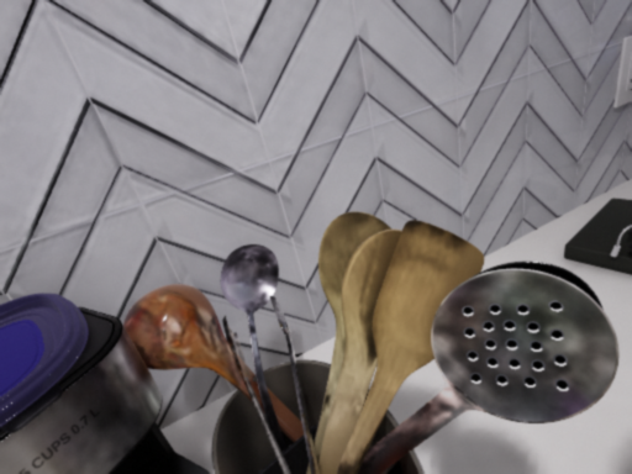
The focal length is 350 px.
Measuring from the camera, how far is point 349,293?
251 mm

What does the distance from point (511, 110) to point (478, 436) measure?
18.87 inches

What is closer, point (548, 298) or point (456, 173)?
point (548, 298)

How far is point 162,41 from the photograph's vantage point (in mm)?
336

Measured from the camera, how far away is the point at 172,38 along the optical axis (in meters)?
0.34

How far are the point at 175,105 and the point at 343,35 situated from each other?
210 mm

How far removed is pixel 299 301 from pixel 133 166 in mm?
274

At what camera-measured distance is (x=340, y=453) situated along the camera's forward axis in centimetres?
27.1

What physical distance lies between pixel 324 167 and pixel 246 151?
10.4 cm

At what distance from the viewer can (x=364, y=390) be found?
0.868ft

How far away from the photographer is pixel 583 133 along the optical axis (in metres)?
0.66

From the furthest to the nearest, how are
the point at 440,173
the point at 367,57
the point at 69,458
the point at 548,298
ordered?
the point at 440,173
the point at 367,57
the point at 69,458
the point at 548,298

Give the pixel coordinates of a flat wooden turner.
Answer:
(441,261)

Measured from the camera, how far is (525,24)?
51.7 cm

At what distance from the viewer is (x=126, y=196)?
0.36 metres

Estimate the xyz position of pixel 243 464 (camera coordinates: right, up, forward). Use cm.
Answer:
(-6.3, -19.7, 30.1)

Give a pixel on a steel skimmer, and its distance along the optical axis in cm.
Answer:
(540, 399), 18.6 cm

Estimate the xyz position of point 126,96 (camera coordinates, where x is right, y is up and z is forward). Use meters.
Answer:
(-0.184, 0.136, 0.338)

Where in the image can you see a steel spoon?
[251,285]

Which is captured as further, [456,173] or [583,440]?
[456,173]
